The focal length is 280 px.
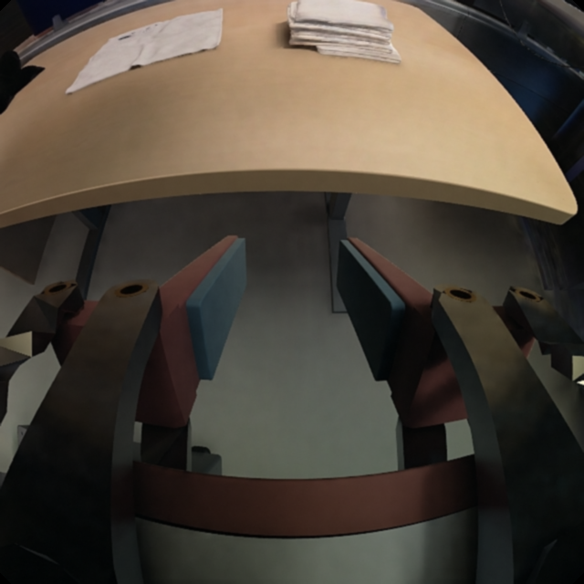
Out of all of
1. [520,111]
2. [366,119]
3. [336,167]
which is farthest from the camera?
[520,111]

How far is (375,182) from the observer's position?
235mm

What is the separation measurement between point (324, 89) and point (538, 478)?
0.358 m

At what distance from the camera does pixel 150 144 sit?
0.233m

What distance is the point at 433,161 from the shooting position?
0.766 ft

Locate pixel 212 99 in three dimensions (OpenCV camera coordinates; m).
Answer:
(-0.091, -0.219, 0.257)

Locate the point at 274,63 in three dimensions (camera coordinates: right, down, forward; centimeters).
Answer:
(-2.4, -30.9, 28.9)

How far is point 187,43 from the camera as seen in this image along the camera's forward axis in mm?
318

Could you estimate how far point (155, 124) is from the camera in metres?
0.244

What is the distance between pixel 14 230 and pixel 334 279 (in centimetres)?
141.6

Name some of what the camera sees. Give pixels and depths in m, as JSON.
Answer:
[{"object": "folded white towel", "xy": [365, 13], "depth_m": 0.279}]

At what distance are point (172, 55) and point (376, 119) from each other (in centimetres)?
34.7

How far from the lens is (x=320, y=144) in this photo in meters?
0.233

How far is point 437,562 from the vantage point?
0.41 inches

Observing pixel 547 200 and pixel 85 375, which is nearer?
pixel 85 375

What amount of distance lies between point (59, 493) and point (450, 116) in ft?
1.345

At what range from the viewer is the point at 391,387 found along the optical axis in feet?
0.183

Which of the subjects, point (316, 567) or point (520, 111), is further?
point (520, 111)
